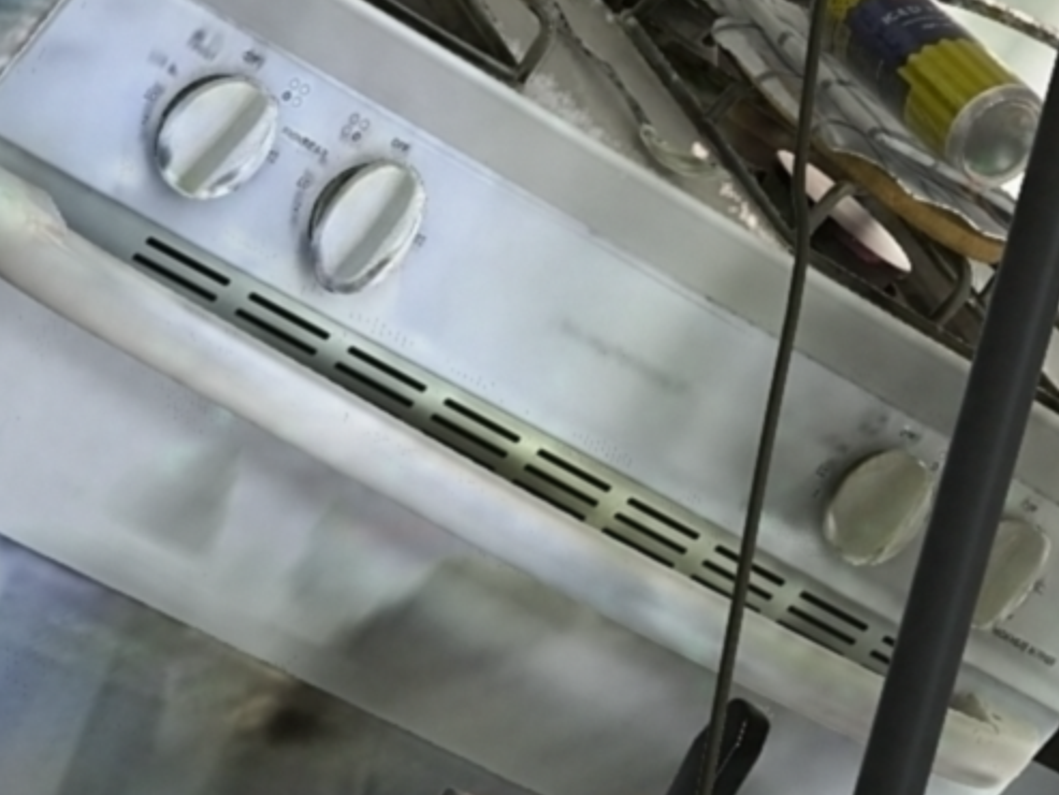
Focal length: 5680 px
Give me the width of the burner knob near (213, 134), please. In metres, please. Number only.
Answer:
0.06
